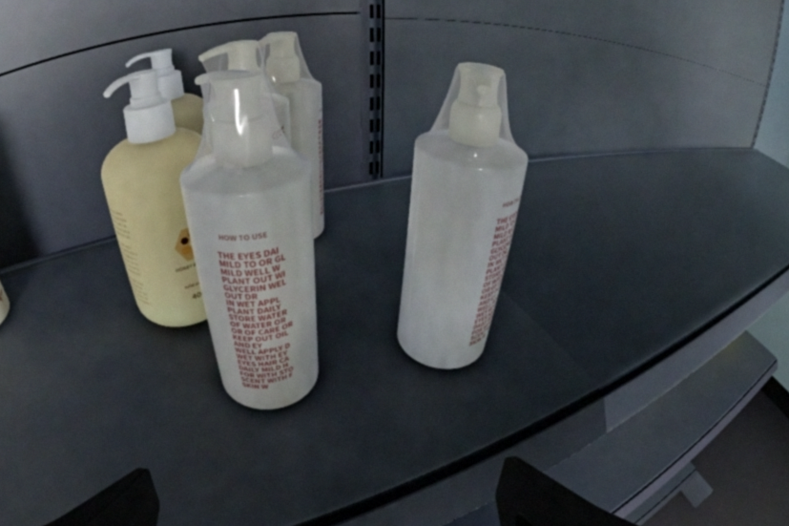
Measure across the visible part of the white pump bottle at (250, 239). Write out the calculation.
Real span: about 5.6 cm
Edges: (190, 241), (313, 237)
Apparent span = sqrt((313 - 190)^2 + (241 - 237)^2) = 123 px
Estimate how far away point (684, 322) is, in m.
0.314
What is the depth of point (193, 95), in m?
0.342
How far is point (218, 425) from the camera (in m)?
0.253
